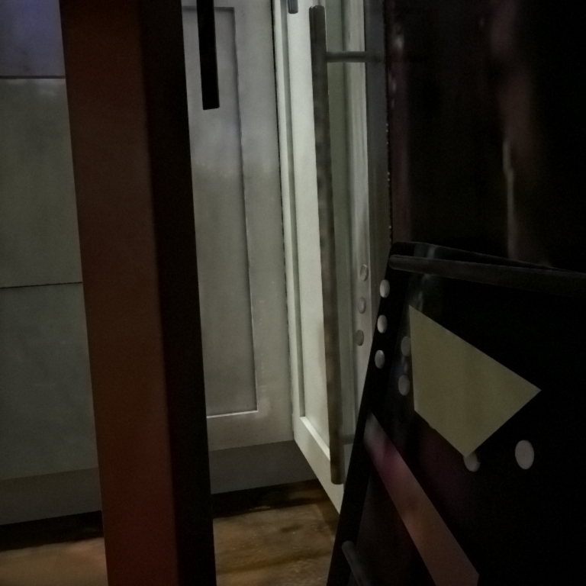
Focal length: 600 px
1. How far does the camera sit from pixel column 375, row 555 (centimeters)? Answer in JSON.
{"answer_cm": 43.9}
2. Say the depth of pixel column 14, row 500. (in centimeters) Answer in JSON.
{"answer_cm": 100.7}
3. Tell me whether pixel column 533, row 414 is closer to the camera than pixel column 38, row 70. Answer in JSON.
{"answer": true}
4. What's the range from the camera to pixel column 468, row 430 (centimeters)? Answer in JSON.
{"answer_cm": 30.5}
